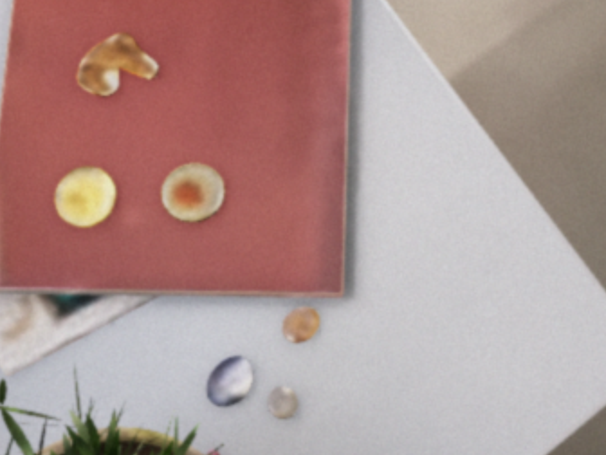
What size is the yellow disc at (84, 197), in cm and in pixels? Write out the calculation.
Physical size ≈ 4.6 cm
Edges: (84, 166), (84, 227)
Apparent size = 227 - 166 = 61 px
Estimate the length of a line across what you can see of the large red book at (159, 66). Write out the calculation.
Physical size ≈ 26.1 cm
Edges: (5, 62), (349, 72)
Apparent size = √((349 - 5)² + (72 - 62)²) = 344 px
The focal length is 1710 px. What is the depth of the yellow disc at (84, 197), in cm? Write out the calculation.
Distance = focal length × physical size / apparent size = 1710 × 4.6 / 61 = 129.0 cm
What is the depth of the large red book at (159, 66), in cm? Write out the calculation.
Distance = focal length × physical size / apparent size = 1710 × 26.1 / 344 = 129.7 cm
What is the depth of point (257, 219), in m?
1.28
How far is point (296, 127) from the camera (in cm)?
131.5
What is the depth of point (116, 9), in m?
1.33
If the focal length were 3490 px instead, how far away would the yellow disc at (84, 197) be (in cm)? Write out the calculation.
Distance = focal length × physical size / apparent size = 3490 × 4.6 / 61 = 263.2 cm
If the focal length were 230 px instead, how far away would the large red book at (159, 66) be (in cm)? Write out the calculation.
Distance = focal length × physical size / apparent size = 230 × 26.1 / 344 = 17.5 cm
